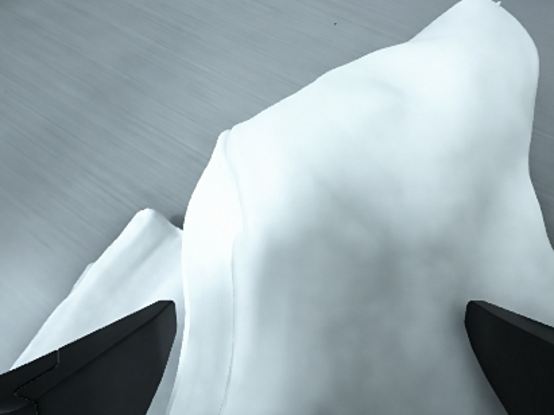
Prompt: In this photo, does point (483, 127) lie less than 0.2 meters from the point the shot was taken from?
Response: Yes

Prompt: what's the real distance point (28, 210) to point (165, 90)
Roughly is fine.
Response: About 0.10 meters

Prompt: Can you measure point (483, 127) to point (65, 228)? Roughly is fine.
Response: About 0.19 meters

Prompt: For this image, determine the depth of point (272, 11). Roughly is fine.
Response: About 0.26 meters

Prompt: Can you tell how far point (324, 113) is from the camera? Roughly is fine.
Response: About 0.11 meters

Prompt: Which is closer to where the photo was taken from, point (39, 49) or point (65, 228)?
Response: Point (65, 228)

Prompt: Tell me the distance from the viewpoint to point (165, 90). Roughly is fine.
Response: About 0.23 meters

